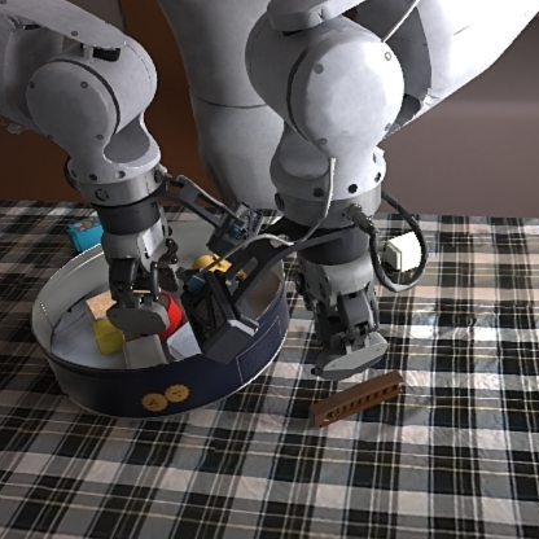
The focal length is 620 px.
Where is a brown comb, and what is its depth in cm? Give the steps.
Pixel: (349, 401)
Endpoints: (310, 418), (403, 378)
Span in pixels = √((403 − 310)² + (418 − 378)²) = 101 px
Actual span ≈ 9.7 cm
Depth = focal length × actual span ÷ span in pixels = 620 × 9.7 ÷ 101 = 59.5 cm
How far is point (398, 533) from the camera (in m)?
0.488
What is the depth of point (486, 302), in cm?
70.9
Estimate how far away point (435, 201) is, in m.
2.114
